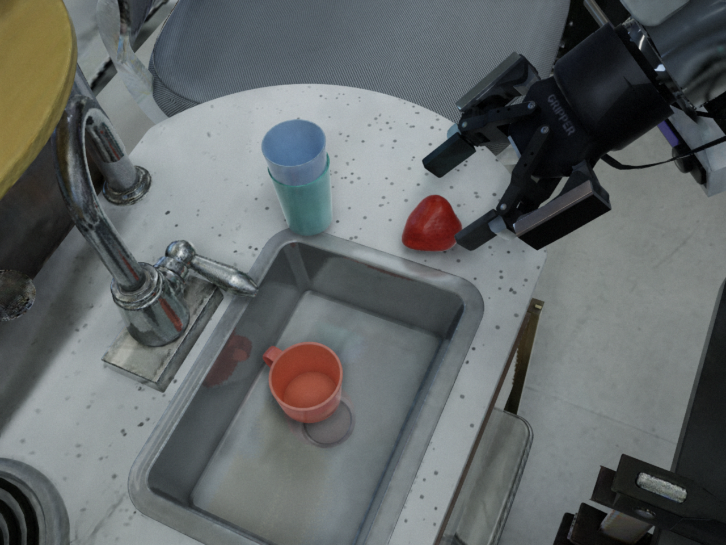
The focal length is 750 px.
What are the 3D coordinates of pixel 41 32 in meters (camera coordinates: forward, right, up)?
(0.406, -0.174, 0.130)

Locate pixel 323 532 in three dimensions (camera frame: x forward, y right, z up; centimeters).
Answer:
(55.7, -2.9, -19.3)

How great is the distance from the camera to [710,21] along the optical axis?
0.437 metres

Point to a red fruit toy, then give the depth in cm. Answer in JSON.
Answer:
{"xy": [427, 226], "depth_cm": 57.5}

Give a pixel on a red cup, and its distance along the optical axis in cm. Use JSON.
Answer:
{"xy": [316, 373], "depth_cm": 62.5}

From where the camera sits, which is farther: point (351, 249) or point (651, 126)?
point (351, 249)

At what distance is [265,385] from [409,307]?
13.6 centimetres

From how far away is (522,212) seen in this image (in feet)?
1.690

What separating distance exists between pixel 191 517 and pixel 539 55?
629mm

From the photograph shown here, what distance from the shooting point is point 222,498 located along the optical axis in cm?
57.9

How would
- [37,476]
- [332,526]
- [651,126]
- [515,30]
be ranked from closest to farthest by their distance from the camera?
[651,126]
[37,476]
[332,526]
[515,30]

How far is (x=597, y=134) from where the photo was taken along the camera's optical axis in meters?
0.486

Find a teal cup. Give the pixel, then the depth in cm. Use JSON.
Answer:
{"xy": [312, 199], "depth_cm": 57.8}

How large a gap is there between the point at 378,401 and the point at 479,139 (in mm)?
221

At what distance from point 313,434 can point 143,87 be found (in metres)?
0.511

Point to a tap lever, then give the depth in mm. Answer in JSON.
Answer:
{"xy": [235, 278], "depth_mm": 565}

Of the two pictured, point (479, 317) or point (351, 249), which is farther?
point (351, 249)

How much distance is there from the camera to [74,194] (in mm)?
440

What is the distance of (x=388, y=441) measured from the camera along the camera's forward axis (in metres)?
0.589

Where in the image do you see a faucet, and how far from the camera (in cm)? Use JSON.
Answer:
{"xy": [72, 161], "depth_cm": 43.7}

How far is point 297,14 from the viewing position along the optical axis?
905 mm

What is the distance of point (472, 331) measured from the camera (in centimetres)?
55.8

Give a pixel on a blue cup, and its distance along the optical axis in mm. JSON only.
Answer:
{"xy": [303, 143], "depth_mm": 585}
